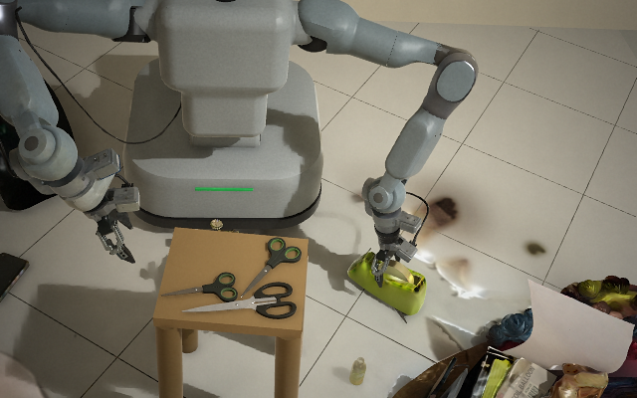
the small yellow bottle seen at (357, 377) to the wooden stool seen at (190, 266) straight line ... 0.58 metres
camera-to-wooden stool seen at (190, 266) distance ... 1.57 metres
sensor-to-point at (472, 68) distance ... 1.67 metres
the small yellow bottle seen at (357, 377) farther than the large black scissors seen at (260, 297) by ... 0.37 metres
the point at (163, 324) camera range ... 1.49 metres
